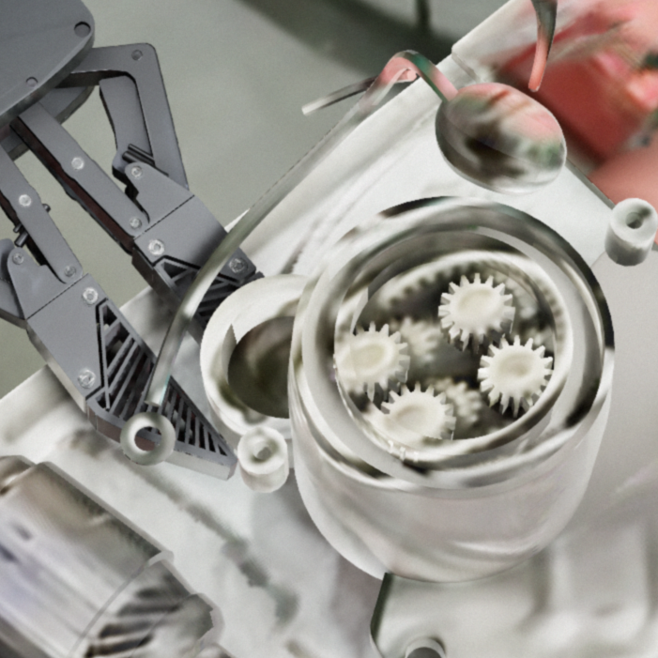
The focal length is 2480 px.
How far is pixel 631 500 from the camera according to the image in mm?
713

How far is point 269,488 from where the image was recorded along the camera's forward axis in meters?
0.65

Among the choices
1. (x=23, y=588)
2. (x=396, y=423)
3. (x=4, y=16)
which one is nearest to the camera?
(x=396, y=423)

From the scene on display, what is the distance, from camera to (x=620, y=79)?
80.4 centimetres

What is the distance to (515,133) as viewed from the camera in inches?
25.95

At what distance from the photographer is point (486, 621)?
701 millimetres

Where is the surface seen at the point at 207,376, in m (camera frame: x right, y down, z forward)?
(-0.034, 0.014, 0.705)

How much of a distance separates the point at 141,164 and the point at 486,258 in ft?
0.47

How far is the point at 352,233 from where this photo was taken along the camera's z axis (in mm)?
658

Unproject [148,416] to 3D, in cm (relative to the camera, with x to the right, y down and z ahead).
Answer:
(-5.2, 2.5, 71.4)

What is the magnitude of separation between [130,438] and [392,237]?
0.10 meters

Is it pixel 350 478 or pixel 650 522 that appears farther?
pixel 650 522

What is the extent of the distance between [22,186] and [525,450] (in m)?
0.19

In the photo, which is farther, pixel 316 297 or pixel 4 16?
pixel 4 16

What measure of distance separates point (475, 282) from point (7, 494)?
6.03 inches

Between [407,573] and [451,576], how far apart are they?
13 mm

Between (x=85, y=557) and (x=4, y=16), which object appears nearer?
(x=85, y=557)

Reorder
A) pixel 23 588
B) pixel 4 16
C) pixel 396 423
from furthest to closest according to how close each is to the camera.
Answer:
pixel 4 16 > pixel 23 588 > pixel 396 423

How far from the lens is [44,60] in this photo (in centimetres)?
74.5

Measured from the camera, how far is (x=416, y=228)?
26.46 inches

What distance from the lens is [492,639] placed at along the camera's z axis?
0.70 meters

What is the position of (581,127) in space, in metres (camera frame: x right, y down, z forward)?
(0.081, -0.065, 0.798)

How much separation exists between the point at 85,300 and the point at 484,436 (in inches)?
6.32
